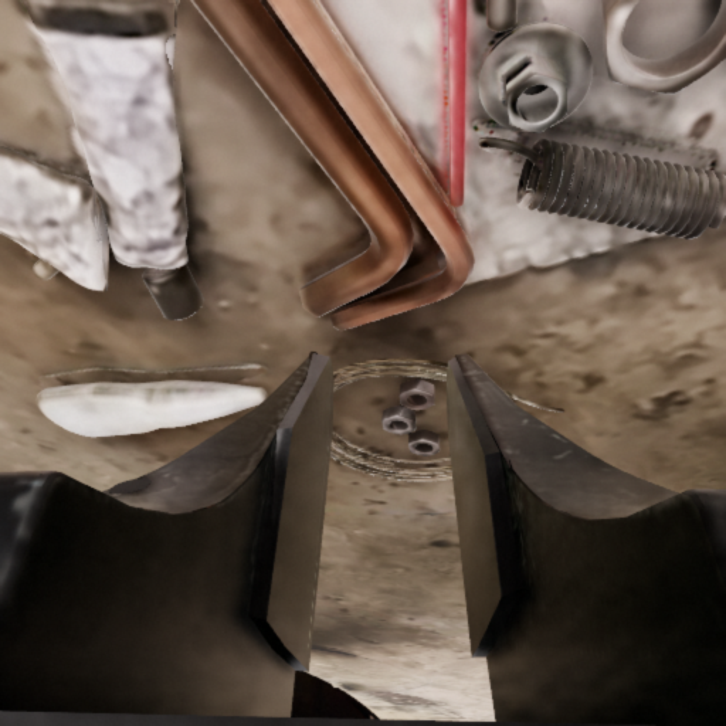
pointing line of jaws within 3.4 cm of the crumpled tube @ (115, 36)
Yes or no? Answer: no
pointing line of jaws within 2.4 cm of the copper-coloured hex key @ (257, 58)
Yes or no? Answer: no
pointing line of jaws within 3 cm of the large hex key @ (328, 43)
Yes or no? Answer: no
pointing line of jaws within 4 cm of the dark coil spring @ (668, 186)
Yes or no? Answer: no
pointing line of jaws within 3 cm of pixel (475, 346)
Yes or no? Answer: no
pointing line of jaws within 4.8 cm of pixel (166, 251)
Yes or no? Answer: no
